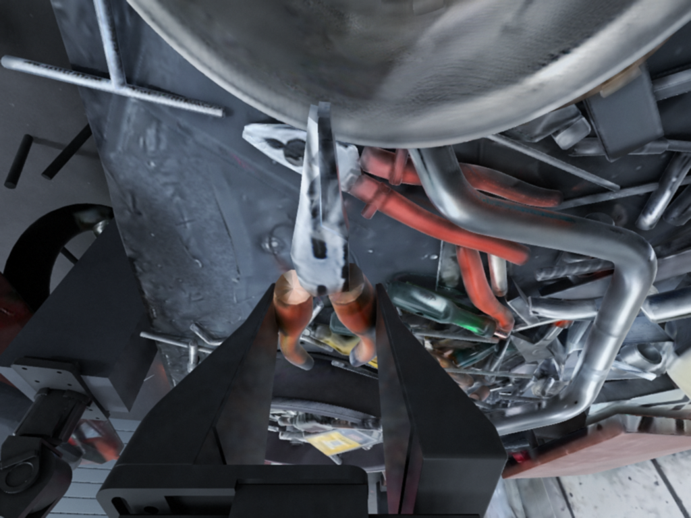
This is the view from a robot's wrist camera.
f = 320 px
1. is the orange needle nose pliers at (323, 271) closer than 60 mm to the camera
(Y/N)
N.
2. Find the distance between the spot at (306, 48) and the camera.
120 mm.
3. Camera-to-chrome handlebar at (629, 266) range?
209 mm.
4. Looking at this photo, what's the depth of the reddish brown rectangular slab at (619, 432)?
383 mm.
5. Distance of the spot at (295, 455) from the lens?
484 mm.
